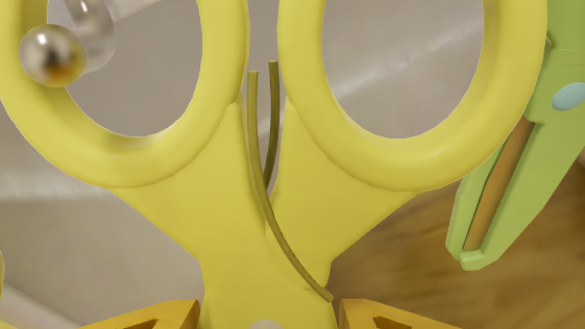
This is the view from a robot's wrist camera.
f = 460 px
Q: gripper pushed 2.4 centimeters where it points... still short of the spot at (516, 187)?
(1) Yes
(2) No
A: (1)
Q: gripper pushed 1.3 centimeters where it points... still short of the spot at (555, 44)?
(1) No
(2) Yes
A: (2)
Q: How much should the claw move across and up or down to aim at the spot at (516, 187)?
(1) right by 6.1 centimeters, then up by 0.2 centimeters
(2) left by 6.1 centimeters, then up by 0.2 centimeters
A: (1)
Q: Should the hand be moved left or right to match up with the spot at (555, 44)?
(1) left
(2) right
A: (2)
